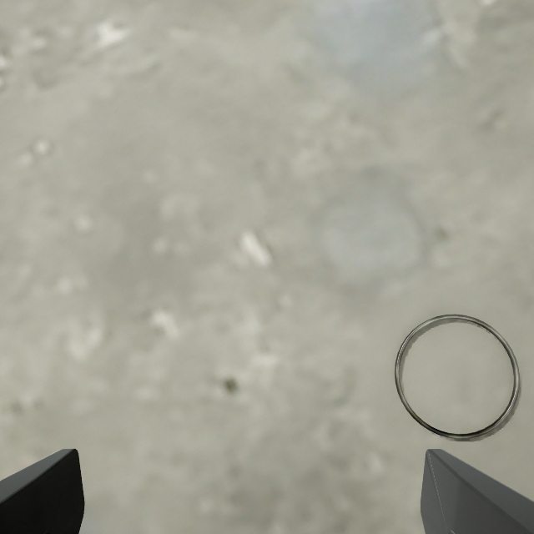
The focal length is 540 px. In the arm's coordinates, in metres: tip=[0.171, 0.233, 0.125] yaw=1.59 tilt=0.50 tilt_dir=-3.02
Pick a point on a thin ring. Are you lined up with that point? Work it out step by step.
Thin ring: at (428, 322)
Going straight down, the gripper lands at: (269, 434)
Offset right in the picture ~ 0.049 m
Offset up in the picture ~ 0.034 m
Picture right, in the arm's axes = (cos(yaw), sin(yaw)) = (cos(1.59), sin(1.59)) = (-0.019, 1.000)
Picture up, in the arm's axes = (-sin(yaw), cos(yaw)) = (-1.000, -0.019)
Move = offset right * picture right + offset up * picture up = 0.049 * (-0.019, 1.000) + 0.034 * (-1.000, -0.019) = (-0.035, 0.048) m
Goal = tip + move = (0.171, 0.233) + (-0.035, 0.048) = (0.136, 0.281) m
Length of the move = sqrt((-0.035)**2 + 0.048**2) = 0.059 m
Lined up (within 0.02 m)? 0.059 >= 0.02, so no
